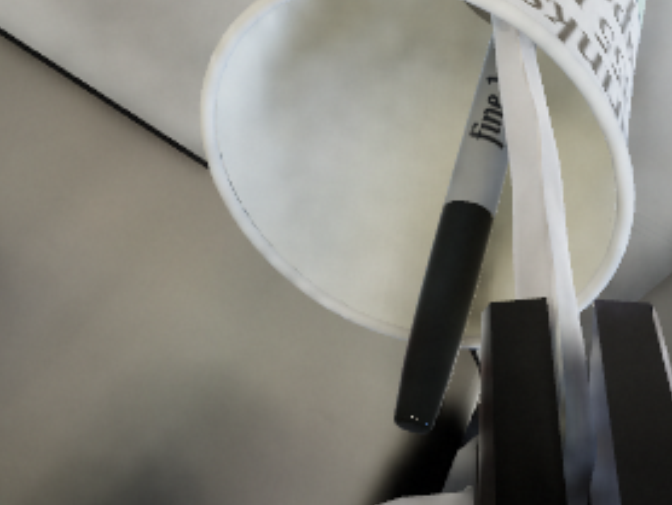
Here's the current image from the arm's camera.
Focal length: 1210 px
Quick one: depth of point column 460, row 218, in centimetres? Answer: 26 cm.
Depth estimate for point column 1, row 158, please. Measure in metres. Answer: 0.38 m.
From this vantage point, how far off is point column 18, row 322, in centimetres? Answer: 35 cm.
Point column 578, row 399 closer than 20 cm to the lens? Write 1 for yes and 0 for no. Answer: 1
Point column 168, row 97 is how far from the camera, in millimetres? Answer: 403 mm.
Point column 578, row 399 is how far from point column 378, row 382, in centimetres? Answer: 27 cm.
